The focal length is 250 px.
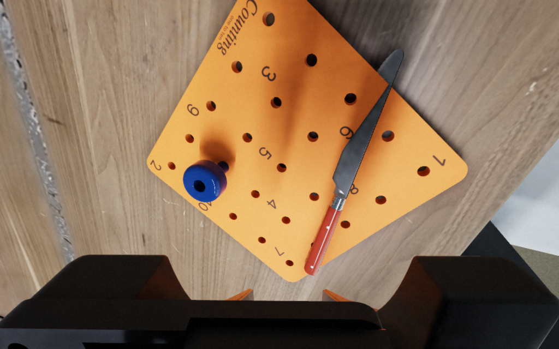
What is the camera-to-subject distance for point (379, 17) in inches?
6.43

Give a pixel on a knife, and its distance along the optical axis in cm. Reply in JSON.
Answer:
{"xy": [322, 241], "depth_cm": 23.1}

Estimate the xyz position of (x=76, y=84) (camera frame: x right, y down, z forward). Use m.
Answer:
(-0.199, -0.088, 0.243)

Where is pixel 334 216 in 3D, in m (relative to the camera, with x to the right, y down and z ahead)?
(0.048, 0.037, 0.217)

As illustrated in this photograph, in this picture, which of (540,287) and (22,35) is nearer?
(540,287)

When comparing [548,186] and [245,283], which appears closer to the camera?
[245,283]

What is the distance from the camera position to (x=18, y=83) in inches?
10.19

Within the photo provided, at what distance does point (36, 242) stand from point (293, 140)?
45.3cm

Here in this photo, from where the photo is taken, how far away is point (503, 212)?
692 mm

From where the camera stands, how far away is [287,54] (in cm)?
17.6

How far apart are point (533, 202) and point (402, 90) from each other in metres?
0.774

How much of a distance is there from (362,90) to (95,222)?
36.4cm

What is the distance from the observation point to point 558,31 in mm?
146

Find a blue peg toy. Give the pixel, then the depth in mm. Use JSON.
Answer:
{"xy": [207, 175], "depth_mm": 190}

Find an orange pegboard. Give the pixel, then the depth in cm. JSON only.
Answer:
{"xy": [289, 252], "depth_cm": 25.9}

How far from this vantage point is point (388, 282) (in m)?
0.259

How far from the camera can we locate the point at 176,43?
20.2 centimetres

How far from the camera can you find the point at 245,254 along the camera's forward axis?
29.1cm

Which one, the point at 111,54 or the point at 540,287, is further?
the point at 111,54
